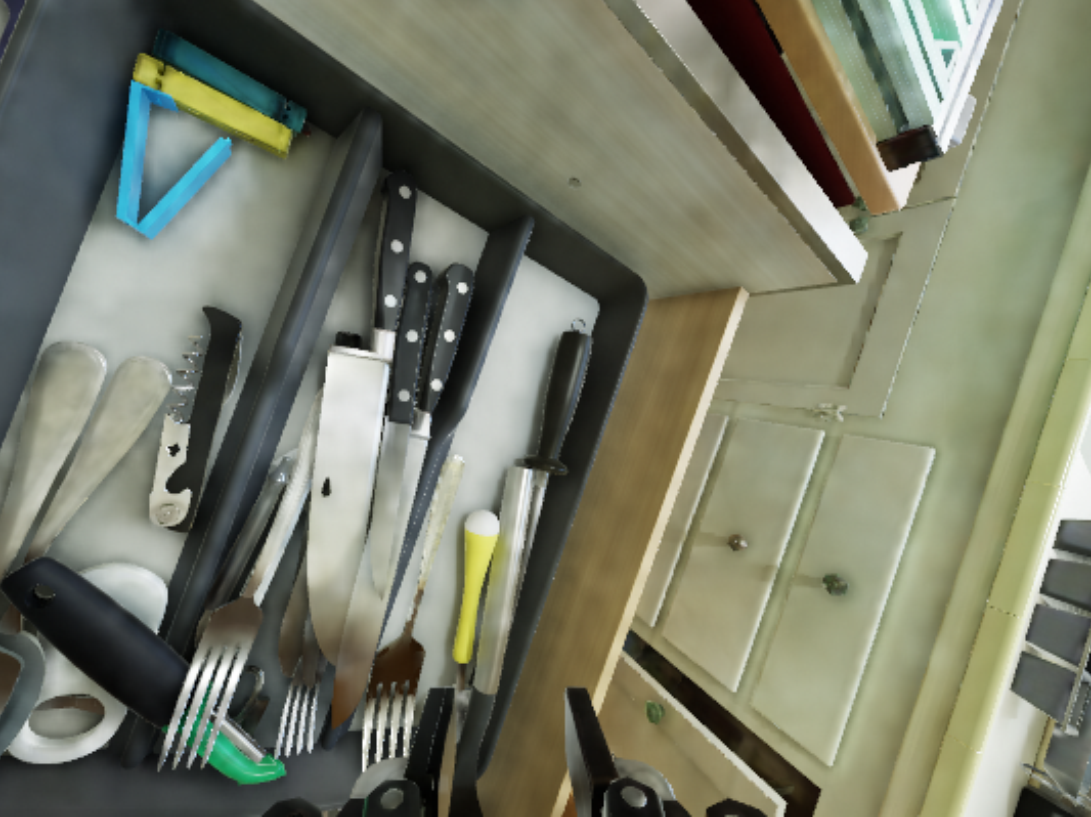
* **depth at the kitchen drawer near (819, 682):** 22.2 in
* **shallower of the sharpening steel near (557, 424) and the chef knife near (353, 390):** The chef knife
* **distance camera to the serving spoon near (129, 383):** 7.9 in
